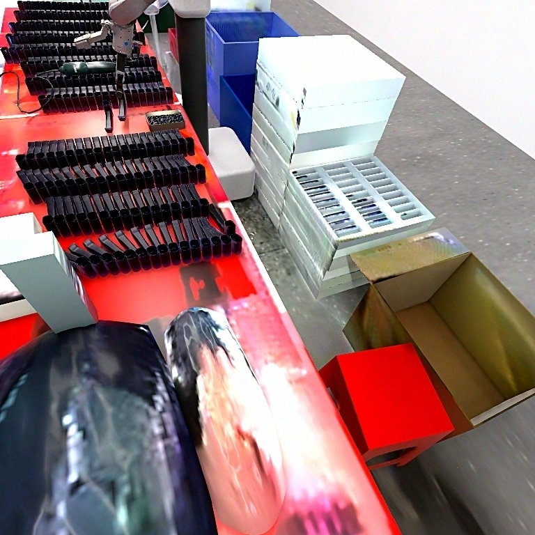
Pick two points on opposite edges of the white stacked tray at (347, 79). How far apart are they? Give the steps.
Actual size ≈ 57.3 cm
Edge pixels: (271, 73), (394, 68)
Size in pixels = √((394 - 271)² + (73 - 68)²) = 123 px
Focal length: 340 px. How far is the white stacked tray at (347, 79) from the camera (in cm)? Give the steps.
Distance = focal length · actual size / size in pixels = 340 · 57.3 / 123 = 158.4 cm
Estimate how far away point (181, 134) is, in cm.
121.9
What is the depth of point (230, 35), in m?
2.675
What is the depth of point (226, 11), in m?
2.570
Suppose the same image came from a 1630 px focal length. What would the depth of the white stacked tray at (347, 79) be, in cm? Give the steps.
Distance = focal length · actual size / size in pixels = 1630 · 57.3 / 123 = 759.3 cm
